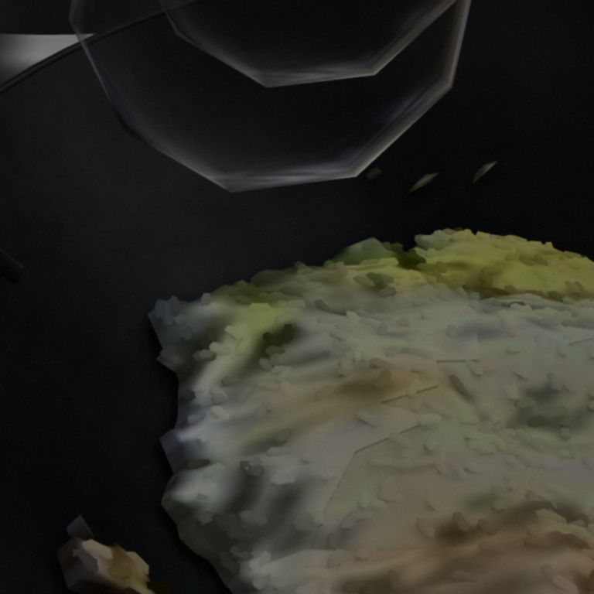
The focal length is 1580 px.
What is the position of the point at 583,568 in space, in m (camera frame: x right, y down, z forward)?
(0.059, 0.056, 0.328)

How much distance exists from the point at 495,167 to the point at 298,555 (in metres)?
0.190

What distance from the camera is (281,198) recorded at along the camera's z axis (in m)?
0.458

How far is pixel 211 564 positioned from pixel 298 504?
0.078ft

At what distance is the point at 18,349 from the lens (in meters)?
0.359

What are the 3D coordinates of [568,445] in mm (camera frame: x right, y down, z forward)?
(65, 36, 378)

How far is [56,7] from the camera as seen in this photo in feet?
2.262

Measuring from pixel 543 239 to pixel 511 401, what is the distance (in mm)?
112

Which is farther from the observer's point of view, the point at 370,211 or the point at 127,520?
the point at 370,211

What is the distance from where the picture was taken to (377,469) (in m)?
0.360

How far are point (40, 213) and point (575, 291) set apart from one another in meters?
0.150

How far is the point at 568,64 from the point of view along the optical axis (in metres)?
0.514

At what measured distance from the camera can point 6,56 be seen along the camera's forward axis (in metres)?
0.688

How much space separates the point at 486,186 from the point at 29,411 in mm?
196

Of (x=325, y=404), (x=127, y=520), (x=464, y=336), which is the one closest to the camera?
(x=127, y=520)

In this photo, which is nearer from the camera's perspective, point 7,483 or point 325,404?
point 7,483

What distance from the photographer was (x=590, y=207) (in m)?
0.497

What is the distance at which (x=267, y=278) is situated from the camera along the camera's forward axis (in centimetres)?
42.7

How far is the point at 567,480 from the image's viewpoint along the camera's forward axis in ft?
1.196

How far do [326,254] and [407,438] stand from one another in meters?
0.104

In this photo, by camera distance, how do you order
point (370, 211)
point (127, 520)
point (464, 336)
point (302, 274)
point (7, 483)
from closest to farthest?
point (7, 483)
point (127, 520)
point (464, 336)
point (302, 274)
point (370, 211)

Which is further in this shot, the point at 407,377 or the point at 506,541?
the point at 407,377

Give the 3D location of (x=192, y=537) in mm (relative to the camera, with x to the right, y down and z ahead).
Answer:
(-23, 52, 345)
